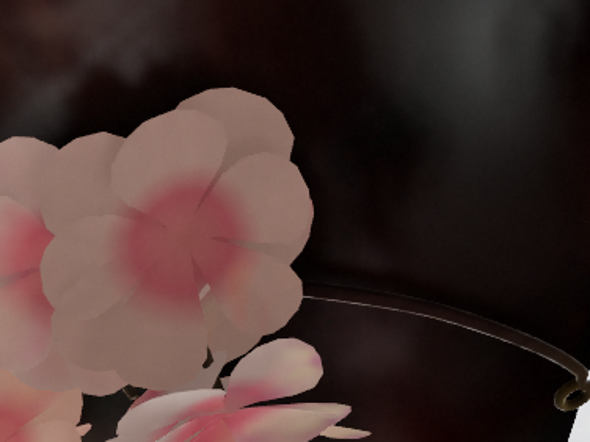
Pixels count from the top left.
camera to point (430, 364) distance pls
approx. 103 mm
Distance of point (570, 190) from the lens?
approx. 82 mm
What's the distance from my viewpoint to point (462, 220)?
approx. 85 mm
